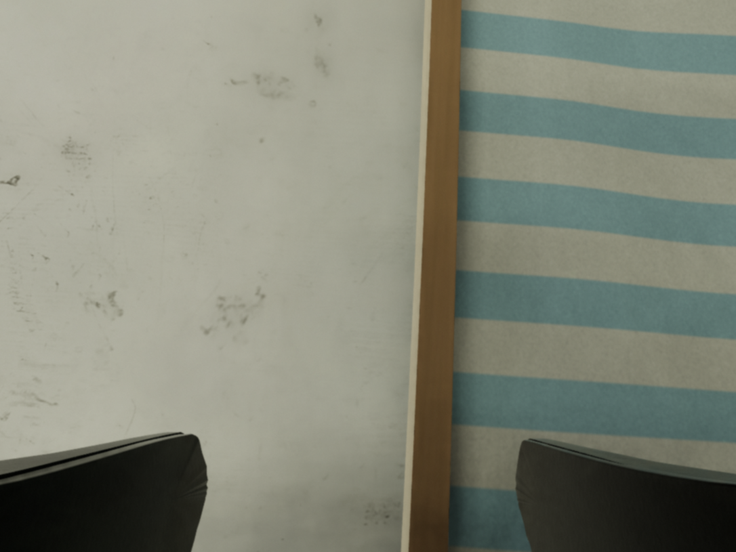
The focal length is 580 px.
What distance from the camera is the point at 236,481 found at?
0.957ft

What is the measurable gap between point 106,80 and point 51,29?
5.3 cm

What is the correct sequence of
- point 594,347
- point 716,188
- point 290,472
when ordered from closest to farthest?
1. point 594,347
2. point 716,188
3. point 290,472

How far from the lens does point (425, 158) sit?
8.21 inches

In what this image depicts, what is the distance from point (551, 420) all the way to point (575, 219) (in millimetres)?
81

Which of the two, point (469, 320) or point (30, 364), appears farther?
point (30, 364)

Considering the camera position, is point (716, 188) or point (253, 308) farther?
point (253, 308)

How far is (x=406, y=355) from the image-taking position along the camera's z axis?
312 mm

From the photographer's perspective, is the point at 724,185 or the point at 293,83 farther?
the point at 293,83

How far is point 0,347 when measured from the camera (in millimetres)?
309

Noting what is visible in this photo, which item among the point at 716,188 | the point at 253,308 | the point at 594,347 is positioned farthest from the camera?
the point at 253,308

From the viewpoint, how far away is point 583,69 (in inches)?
10.05

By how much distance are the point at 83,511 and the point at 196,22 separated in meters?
0.365

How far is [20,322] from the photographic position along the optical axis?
0.313m

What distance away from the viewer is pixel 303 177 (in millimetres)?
342

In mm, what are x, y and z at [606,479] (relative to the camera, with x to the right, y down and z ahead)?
(31, 26, 75)

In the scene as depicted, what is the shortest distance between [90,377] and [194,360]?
5.4cm

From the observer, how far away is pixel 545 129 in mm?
245

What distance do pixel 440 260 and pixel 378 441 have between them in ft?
0.452

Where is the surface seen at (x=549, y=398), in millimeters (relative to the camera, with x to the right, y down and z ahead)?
(67, 45, 213)

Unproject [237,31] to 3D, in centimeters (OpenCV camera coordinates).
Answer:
(-8.3, -15.5, 37.2)

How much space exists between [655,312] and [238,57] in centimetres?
28.1

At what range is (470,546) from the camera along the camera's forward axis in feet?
0.639
